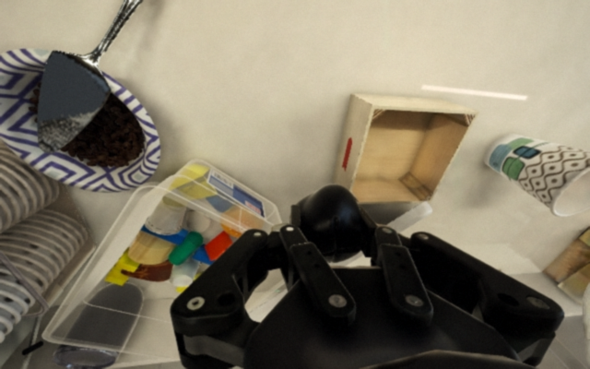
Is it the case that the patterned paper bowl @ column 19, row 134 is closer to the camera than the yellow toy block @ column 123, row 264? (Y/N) Y.
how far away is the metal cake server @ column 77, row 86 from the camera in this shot 19.4 centimetres.
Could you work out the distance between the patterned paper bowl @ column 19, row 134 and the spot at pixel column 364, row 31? 38.5 centimetres.
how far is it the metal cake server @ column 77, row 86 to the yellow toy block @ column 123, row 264 27.5 centimetres.
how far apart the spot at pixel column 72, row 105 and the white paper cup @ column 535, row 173 54.4 centimetres.
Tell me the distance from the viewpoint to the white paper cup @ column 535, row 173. 27.9 centimetres.
